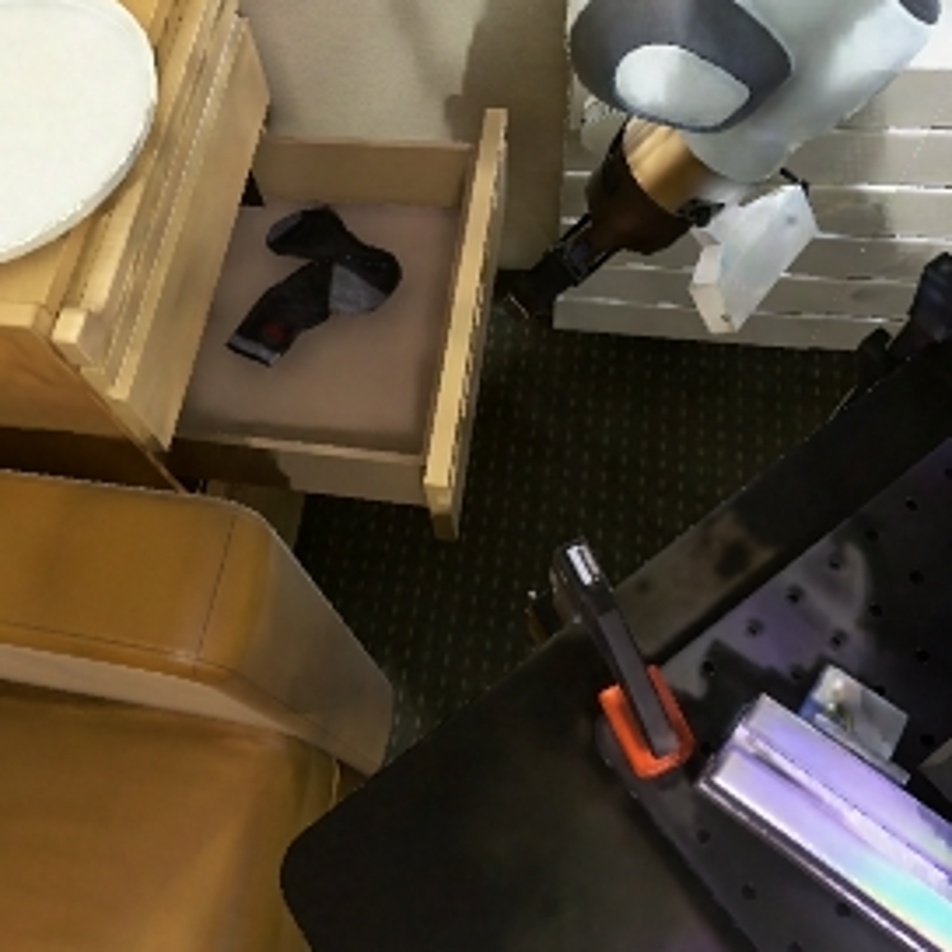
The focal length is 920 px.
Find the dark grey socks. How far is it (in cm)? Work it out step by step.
Position in the image: (372, 278)
Opposite edges: (257, 359), (353, 232)
Size in pixels = √((353 − 257)² + (359 − 232)²) = 159 px
Real size ≈ 16.7 cm
Depth = focal length × real size ÷ size in pixels = 920 × 16.7 ÷ 159 = 96.6 cm
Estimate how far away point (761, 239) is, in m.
0.600
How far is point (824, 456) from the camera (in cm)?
46.8
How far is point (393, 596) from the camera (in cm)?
120.8
